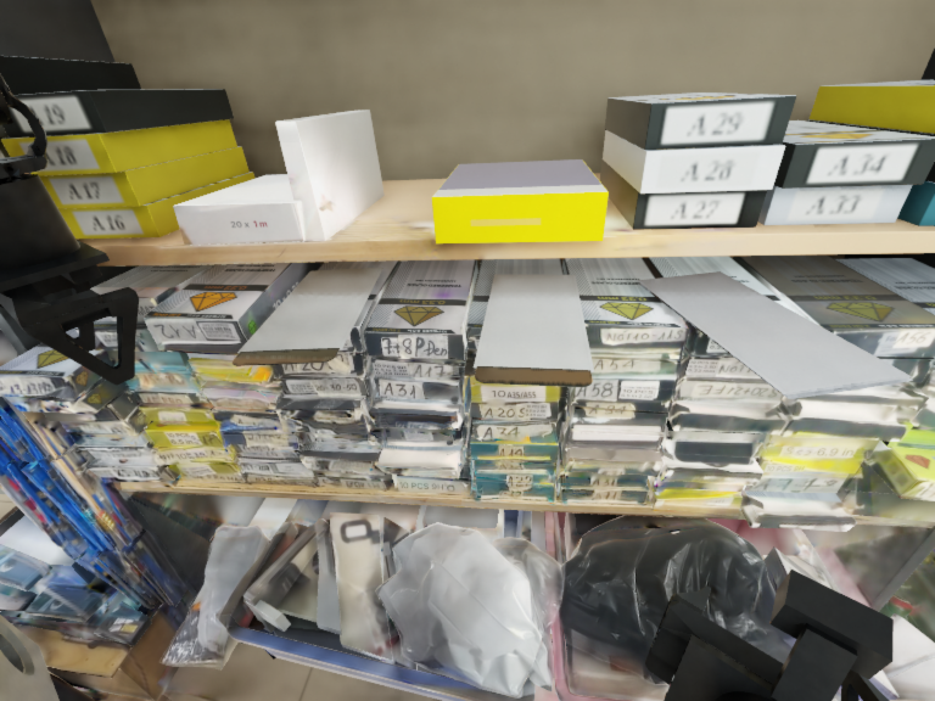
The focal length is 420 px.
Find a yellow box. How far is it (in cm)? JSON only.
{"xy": [482, 206], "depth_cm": 32.8}
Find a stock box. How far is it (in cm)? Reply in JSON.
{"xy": [754, 163], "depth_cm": 31.1}
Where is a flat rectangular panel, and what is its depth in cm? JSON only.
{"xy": [329, 295], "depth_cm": 44.7}
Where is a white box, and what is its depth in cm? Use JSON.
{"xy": [234, 212], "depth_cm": 36.4}
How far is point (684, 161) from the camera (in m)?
0.315
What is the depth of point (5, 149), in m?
0.374
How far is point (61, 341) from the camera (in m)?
0.300
